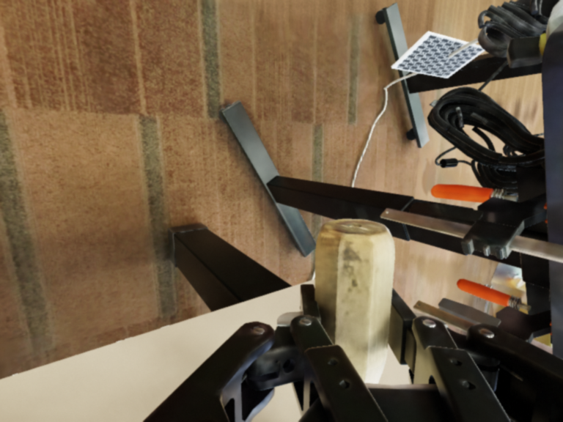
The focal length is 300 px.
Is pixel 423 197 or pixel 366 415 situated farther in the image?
pixel 423 197

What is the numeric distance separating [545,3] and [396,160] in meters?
0.952

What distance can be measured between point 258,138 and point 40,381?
30.41 inches

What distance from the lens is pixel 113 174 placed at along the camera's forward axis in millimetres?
784

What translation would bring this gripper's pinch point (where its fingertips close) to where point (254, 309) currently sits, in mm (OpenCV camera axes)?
(-71, 83, 234)

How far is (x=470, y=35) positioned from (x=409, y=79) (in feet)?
2.159

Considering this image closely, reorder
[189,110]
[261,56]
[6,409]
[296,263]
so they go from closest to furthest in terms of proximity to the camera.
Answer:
[6,409] → [189,110] → [261,56] → [296,263]

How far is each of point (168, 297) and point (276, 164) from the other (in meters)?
0.562

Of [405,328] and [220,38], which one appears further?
[220,38]

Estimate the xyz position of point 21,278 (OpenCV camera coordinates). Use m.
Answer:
(-0.630, 0.164, 0.720)

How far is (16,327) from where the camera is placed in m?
0.732

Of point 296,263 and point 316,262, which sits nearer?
point 316,262

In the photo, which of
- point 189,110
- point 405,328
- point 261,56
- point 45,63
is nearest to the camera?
point 405,328

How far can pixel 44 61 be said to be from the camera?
67.0 centimetres

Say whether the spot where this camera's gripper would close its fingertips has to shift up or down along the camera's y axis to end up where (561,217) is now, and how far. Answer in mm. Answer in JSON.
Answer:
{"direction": "up", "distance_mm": 43}

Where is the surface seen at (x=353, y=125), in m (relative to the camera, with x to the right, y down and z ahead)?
(0.296, -0.350, 1.217)

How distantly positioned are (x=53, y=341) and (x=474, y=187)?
1.010 m

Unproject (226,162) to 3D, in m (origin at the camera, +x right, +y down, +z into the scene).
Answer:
(-0.175, -0.156, 0.949)

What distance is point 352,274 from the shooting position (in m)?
0.125

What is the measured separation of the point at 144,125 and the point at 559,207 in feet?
2.792

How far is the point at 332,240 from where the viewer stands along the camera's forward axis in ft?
0.418

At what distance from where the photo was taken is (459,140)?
40.5 centimetres

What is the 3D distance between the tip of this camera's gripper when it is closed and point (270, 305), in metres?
0.261

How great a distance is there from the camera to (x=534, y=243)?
0.306m

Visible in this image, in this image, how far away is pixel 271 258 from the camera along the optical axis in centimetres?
111.5

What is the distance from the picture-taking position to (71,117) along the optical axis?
0.715 metres

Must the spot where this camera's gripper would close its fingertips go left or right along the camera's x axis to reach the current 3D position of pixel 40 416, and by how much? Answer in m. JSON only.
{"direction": "left", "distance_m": 0.232}
